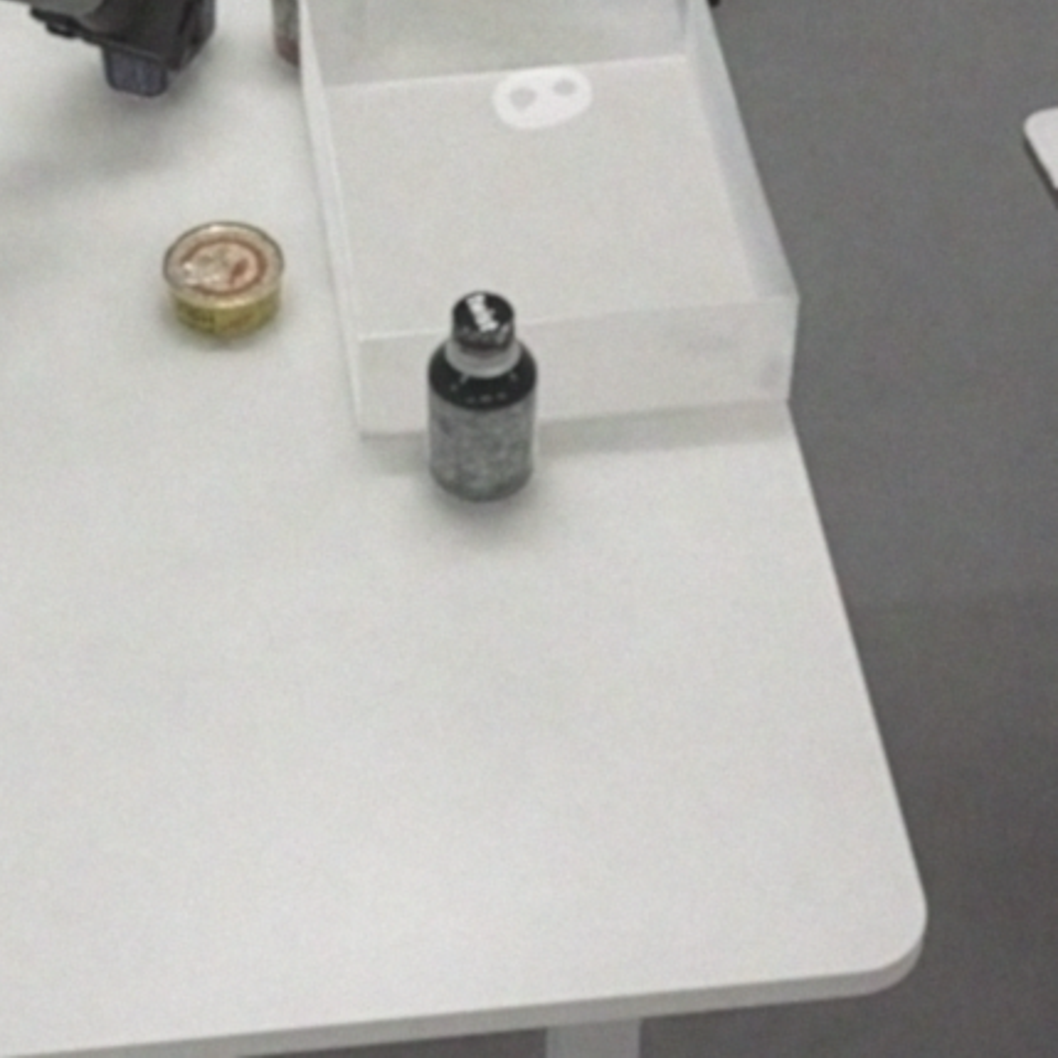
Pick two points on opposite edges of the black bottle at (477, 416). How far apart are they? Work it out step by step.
True span ≈ 6.4 cm
Opposite edges: (426, 416), (537, 416)
Apparent span = 537 - 426 = 111 px
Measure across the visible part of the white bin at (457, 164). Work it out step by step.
True span ≈ 27.2 cm
Opposite edges: (323, 215), (756, 173)
Apparent span = √((756 - 323)² + (215 - 173)²) = 435 px
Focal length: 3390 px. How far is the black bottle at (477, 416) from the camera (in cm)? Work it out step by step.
Depth = focal length × true span / apparent span = 3390 × 6.4 / 111 = 195.5 cm
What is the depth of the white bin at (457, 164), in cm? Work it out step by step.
Depth = focal length × true span / apparent span = 3390 × 27.2 / 435 = 212.0 cm
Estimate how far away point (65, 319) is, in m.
2.126
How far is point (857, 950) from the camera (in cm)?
176.4
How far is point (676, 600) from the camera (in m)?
1.942
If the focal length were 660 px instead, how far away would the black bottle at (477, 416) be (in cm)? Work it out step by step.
Depth = focal length × true span / apparent span = 660 × 6.4 / 111 = 38.1 cm
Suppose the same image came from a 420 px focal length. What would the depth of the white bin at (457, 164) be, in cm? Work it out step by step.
Depth = focal length × true span / apparent span = 420 × 27.2 / 435 = 26.3 cm
